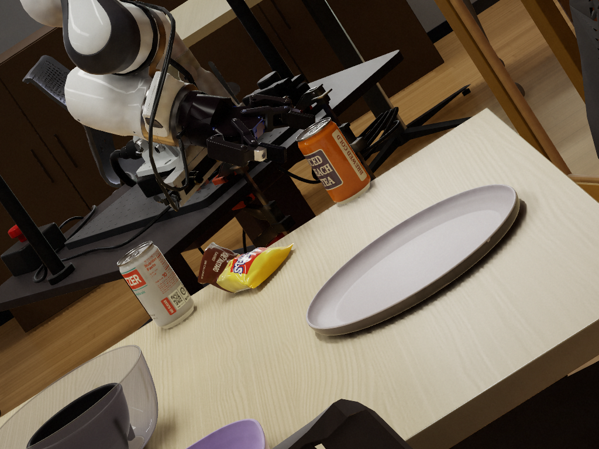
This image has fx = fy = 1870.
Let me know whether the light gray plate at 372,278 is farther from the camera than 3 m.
No.
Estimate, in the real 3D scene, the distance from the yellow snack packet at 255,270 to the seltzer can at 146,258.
0.15 m.
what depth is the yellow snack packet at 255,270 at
2.32 m.
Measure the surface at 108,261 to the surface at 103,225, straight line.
0.23 m.
